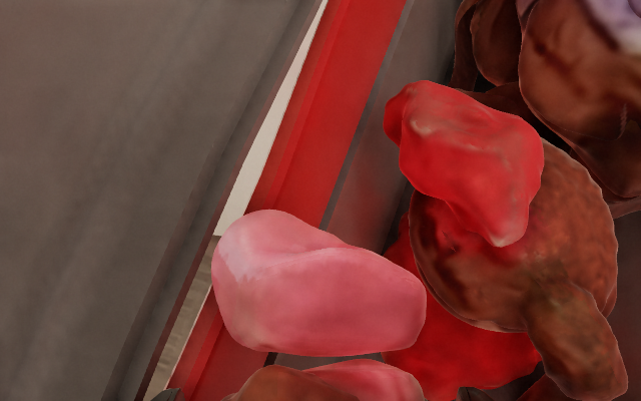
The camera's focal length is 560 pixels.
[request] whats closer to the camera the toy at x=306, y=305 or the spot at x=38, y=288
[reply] The toy at x=306, y=305
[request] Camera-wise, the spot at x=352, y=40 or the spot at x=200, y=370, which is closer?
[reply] The spot at x=200, y=370
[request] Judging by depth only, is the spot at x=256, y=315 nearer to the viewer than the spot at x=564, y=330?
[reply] Yes
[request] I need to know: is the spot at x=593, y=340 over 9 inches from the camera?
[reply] No
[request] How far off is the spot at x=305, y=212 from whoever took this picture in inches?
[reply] 5.1 inches
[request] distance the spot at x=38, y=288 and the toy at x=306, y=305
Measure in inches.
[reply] 2.2 inches
